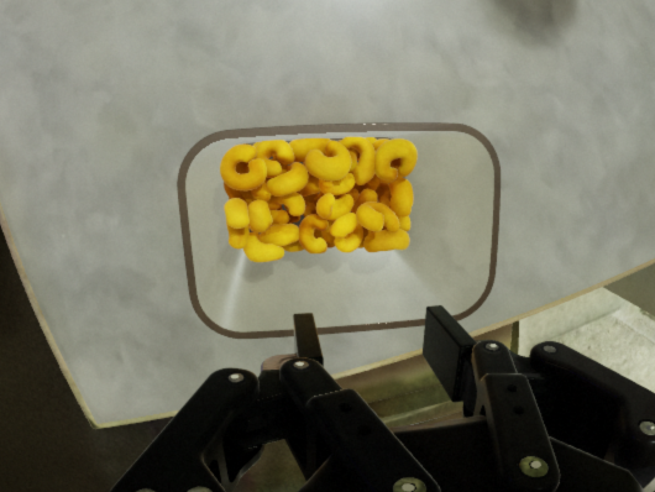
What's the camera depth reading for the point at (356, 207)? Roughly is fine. 13 inches.
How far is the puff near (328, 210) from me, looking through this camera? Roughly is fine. 12 inches.
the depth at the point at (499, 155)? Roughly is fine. 14 inches.
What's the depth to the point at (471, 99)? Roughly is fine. 14 inches.
